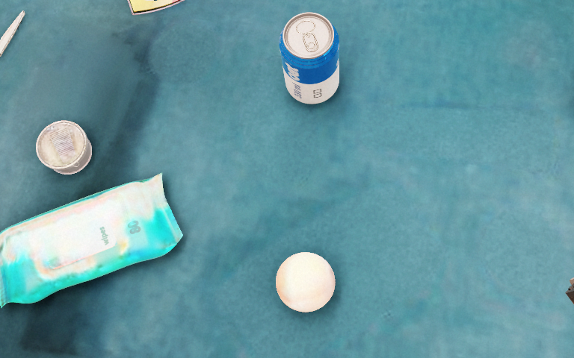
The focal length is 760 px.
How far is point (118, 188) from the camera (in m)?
0.862
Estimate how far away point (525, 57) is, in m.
0.911
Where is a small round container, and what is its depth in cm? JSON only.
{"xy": [87, 155], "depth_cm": 89.8}
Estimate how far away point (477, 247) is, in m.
0.845
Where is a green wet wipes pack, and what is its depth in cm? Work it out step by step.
Pixel: (63, 247)
Edges: (68, 203), (95, 278)
Apparent span = sqrt((95 - 68)^2 + (278 - 203)^2) = 80 px
Physical span ≈ 9.1 cm
Distance = focal length * physical span / apparent span = 760 * 9.1 / 80 = 86.5 cm
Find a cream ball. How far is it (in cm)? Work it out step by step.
Pixel: (304, 278)
Edges: (275, 281), (334, 281)
Apparent span = 334 - 275 = 59 px
Physical span ≈ 6.2 cm
Distance = focal length * physical span / apparent span = 760 * 6.2 / 59 = 79.9 cm
